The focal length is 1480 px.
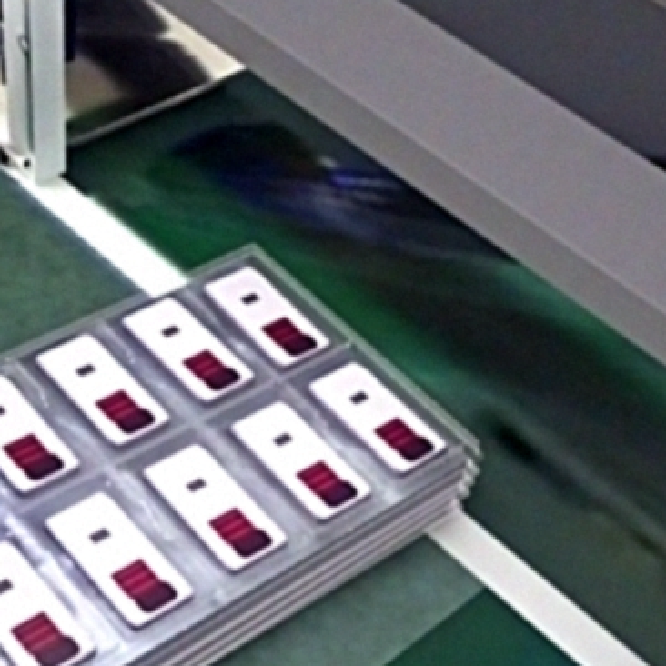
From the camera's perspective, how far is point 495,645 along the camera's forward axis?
4.410 feet

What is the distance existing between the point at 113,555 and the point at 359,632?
0.24 m

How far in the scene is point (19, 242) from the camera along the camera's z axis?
5.508 feet

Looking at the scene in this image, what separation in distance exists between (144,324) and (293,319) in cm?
14.8

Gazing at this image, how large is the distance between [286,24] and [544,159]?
0.493 feet

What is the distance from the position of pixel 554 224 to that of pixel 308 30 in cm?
17.3

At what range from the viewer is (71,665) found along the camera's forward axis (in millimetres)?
1172

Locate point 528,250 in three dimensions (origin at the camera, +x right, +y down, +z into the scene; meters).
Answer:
(0.086, -0.036, 0.656)

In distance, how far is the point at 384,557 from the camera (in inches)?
55.33

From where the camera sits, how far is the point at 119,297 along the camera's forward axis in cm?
163.1

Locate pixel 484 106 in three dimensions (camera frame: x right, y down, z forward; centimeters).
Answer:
(7.2, -10.7, 70.6)

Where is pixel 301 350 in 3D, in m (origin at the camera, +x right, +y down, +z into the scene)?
(-0.031, 0.017, 1.462)

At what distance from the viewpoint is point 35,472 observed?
4.308 ft

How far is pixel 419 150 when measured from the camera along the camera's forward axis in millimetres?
682

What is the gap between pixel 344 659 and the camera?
4.316 ft

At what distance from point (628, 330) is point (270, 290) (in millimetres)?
912

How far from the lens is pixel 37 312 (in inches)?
63.01

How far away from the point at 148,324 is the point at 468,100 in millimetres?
804
